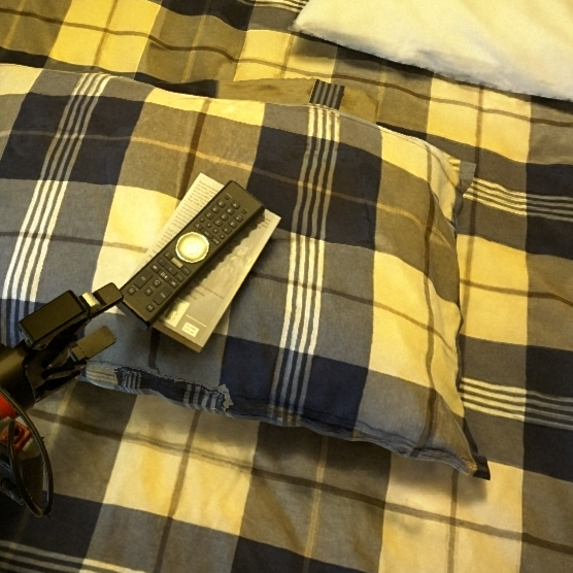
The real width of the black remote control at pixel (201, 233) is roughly 4.8 centimeters.
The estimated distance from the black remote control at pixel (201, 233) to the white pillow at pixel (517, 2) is 70.1 centimeters.
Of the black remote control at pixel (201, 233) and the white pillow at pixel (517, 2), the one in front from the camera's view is the black remote control.
